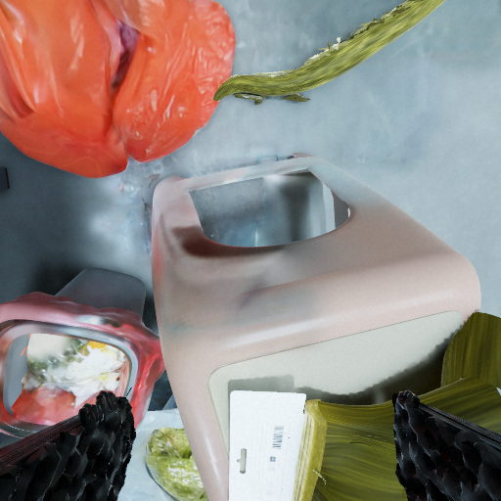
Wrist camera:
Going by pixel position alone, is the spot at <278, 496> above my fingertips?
no
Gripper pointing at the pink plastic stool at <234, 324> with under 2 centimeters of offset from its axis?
no
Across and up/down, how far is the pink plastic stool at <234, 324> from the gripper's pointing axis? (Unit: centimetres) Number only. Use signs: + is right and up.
(-1.4, -3.2)
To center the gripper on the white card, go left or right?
right
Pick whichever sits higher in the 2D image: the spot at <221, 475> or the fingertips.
the fingertips
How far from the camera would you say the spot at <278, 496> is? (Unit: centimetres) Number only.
25.9
